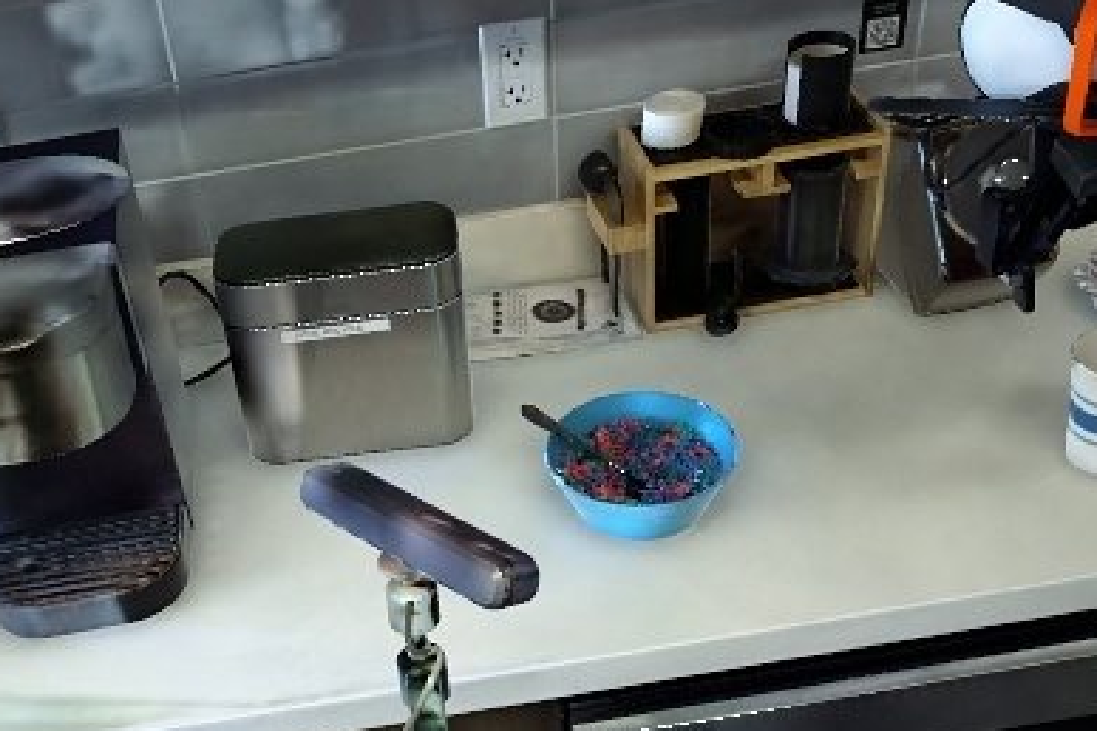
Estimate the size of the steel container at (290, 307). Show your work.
Actual span ≈ 23.4 cm
Opposite edges: (228, 348), (467, 318)
Apparent span = √((467 − 228)² + (348 − 318)²) = 241 px
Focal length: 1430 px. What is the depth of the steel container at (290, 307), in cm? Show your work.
Depth = focal length × actual span ÷ apparent span = 1430 × 23.4 ÷ 241 = 138.8 cm
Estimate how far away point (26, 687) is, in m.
1.279
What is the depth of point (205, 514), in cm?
143.3
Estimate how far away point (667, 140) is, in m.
1.483
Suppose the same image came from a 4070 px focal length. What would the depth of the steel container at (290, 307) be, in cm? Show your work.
Depth = focal length × actual span ÷ apparent span = 4070 × 23.4 ÷ 241 = 395.2 cm
